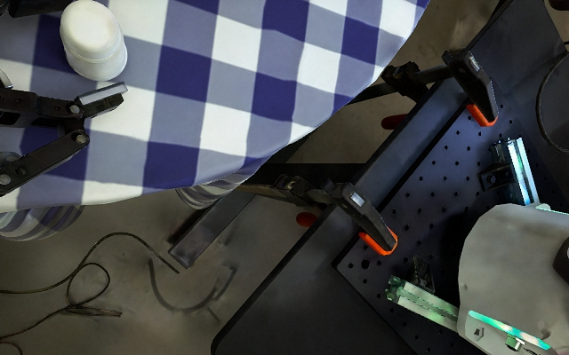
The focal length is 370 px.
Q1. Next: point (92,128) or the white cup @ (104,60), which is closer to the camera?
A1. It looks like the white cup @ (104,60) is nearer.

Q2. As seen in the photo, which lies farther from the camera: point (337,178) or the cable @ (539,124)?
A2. Point (337,178) is farther.

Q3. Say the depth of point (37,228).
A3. 17.7 inches from the camera.

